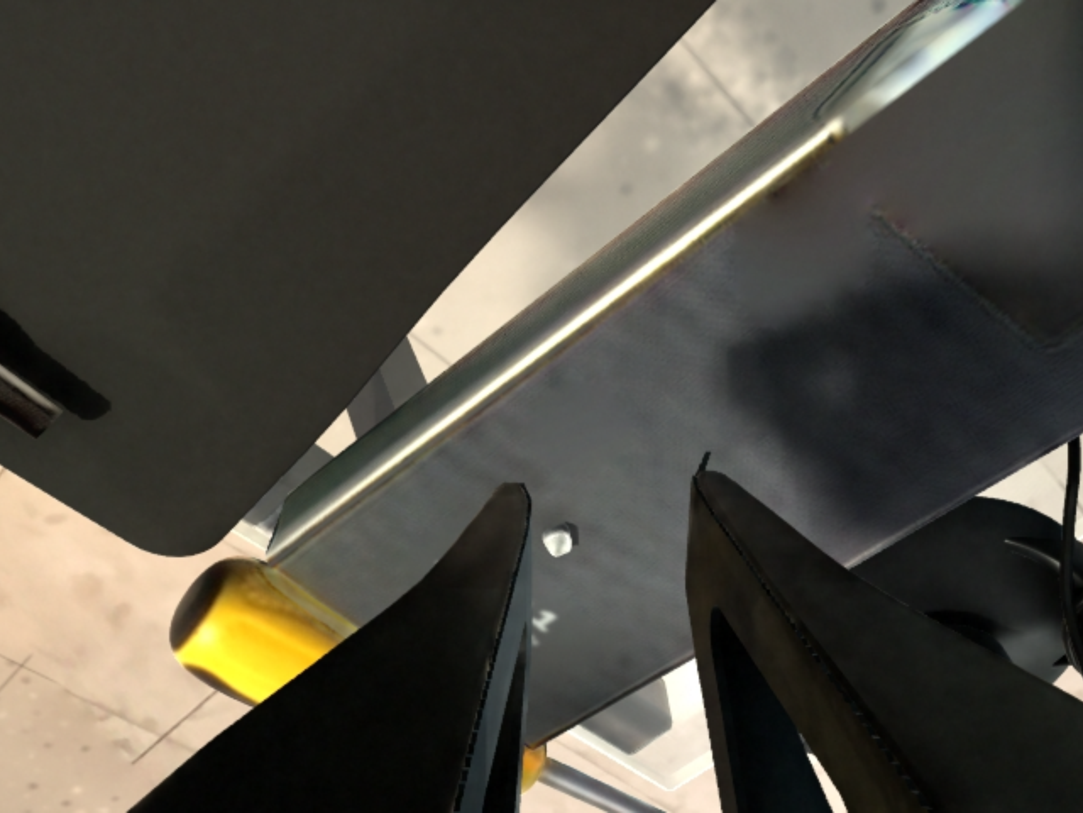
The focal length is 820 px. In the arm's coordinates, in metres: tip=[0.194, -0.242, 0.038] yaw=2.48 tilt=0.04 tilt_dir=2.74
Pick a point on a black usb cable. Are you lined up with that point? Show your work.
Black usb cable: pixel (1063, 575)
Where the gripper would land: (581, 325)
Error right in the image: about 0.126 m
Error up in the image: about -0.077 m
Image right, in the arm's axes = (cos(yaw), sin(yaw)) = (cos(2.48), sin(2.48)) = (-0.789, 0.614)
Image up, in the arm's axes = (-sin(yaw), cos(yaw)) = (-0.614, -0.789)
Move = error right * image right + error up * image up = 0.126 * (-0.789, 0.614) + (-0.077) * (-0.614, -0.789) = (-0.052, 0.138) m
Target = tip + move = (0.194, -0.242) + (-0.052, 0.138) = (0.142, -0.104) m
Distance to move = sqrt((-0.052)^2 + 0.138^2) = 0.147 m
Lined up (within 0.02 m)? 0.147 >= 0.02, so no
